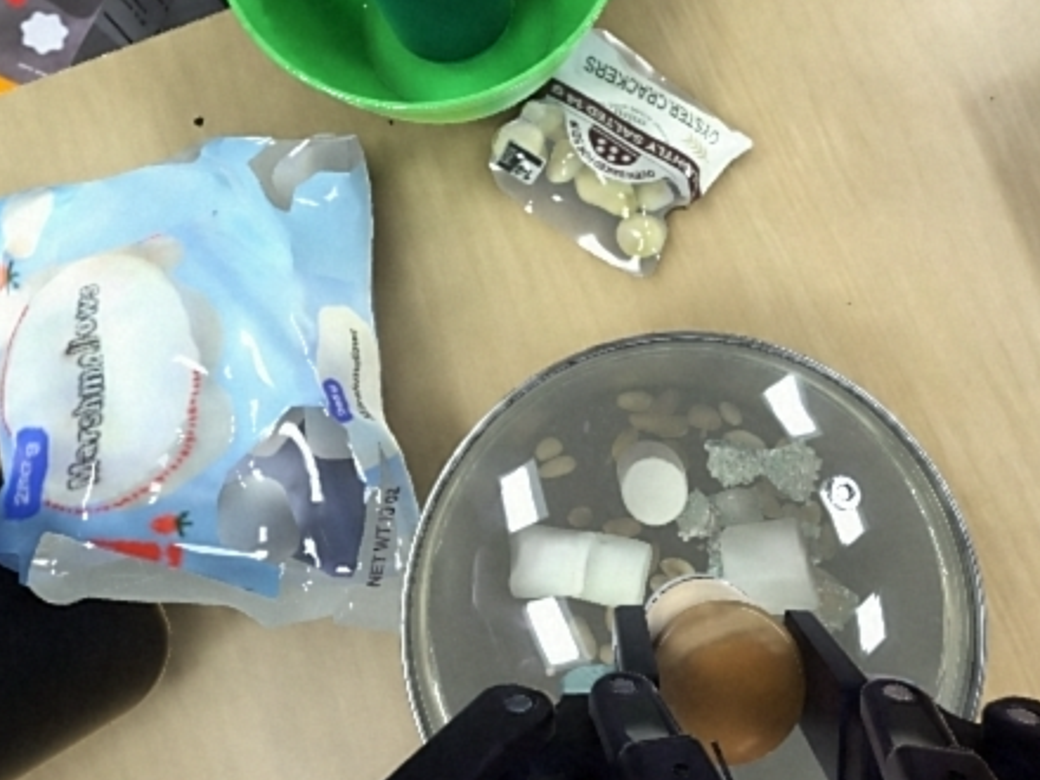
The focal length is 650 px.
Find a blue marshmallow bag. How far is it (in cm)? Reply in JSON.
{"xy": [126, 412], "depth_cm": 21.0}
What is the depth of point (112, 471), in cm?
20.2
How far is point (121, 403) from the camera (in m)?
0.211
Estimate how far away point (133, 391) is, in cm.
21.4
